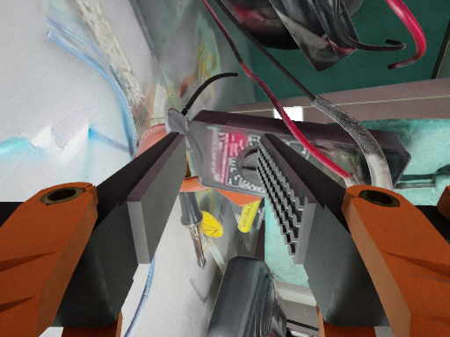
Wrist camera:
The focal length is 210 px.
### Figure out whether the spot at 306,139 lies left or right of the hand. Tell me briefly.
Looks like right.

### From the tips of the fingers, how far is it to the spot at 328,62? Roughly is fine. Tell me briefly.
Looks like 15 cm.

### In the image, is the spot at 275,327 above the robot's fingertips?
No.

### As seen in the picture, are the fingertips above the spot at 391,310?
Yes.

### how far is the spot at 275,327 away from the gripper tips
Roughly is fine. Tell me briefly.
Something like 43 cm.

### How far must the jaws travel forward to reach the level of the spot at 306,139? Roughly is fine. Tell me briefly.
About 3 cm along the axis.

